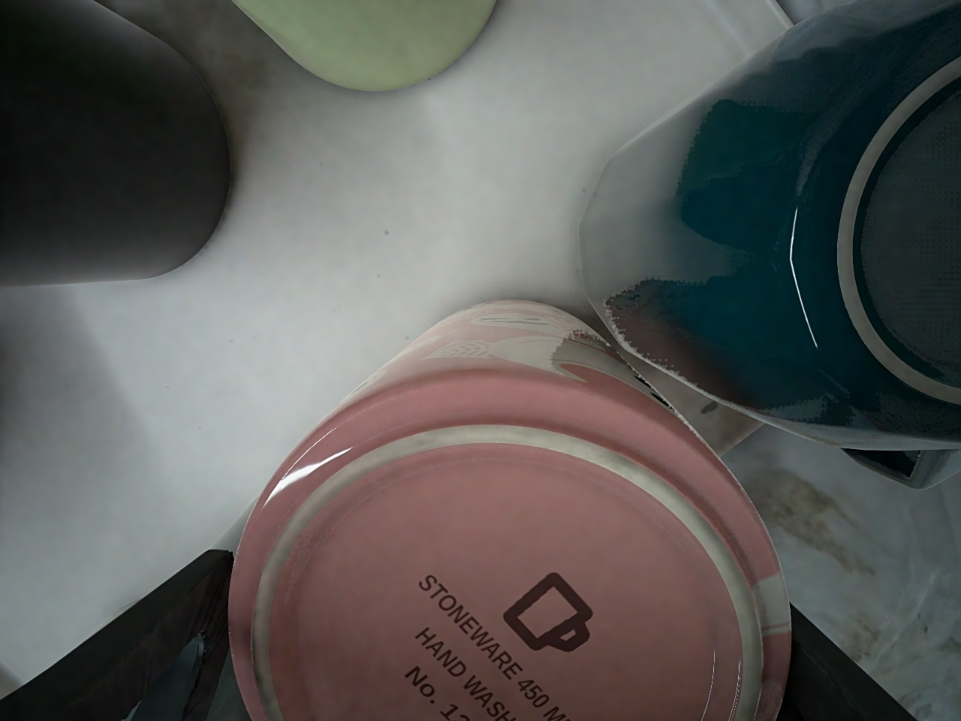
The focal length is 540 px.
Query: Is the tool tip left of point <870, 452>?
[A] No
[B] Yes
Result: B
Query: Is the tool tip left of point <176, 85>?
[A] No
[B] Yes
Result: A
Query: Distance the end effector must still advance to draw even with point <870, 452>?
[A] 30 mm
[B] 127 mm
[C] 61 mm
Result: C
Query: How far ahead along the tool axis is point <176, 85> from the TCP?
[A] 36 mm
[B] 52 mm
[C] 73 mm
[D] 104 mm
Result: D
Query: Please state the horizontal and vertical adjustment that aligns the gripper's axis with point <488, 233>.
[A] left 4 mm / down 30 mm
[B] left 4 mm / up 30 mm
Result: B
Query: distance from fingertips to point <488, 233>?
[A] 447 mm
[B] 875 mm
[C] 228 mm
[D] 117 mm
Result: D
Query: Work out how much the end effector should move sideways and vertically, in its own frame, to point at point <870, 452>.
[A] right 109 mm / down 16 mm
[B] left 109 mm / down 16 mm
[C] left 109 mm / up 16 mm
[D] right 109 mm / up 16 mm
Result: A
